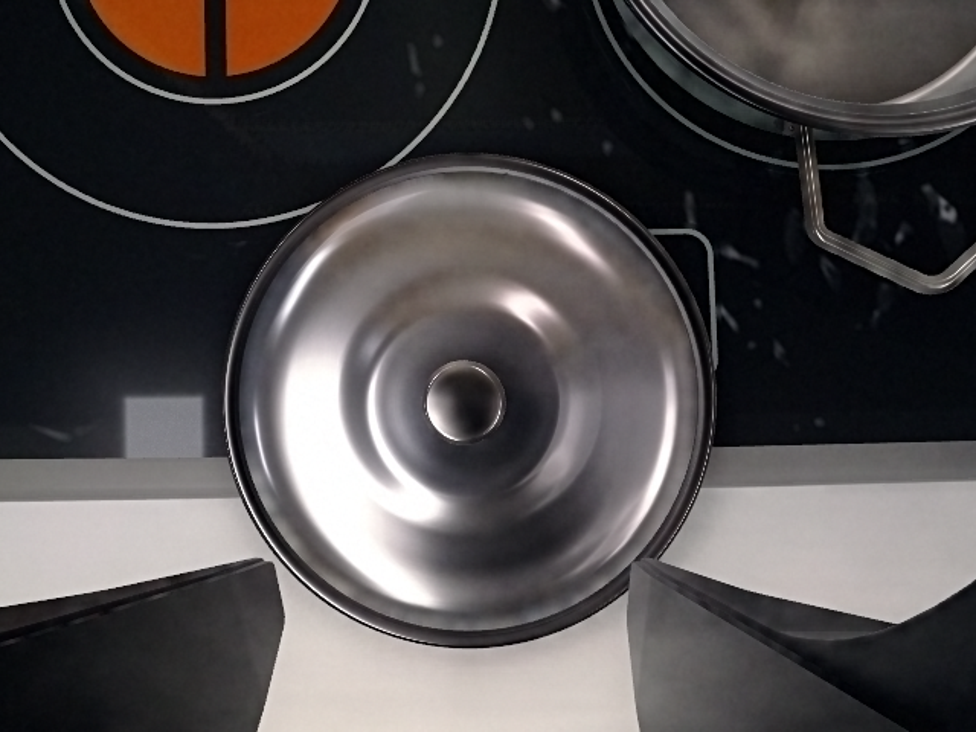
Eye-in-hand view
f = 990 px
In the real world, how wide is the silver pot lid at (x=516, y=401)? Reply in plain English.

The physical width of the silver pot lid at (x=516, y=401) comes out to 3.6in.

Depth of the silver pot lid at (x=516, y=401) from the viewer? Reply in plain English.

The silver pot lid at (x=516, y=401) is at a depth of 6.8in.

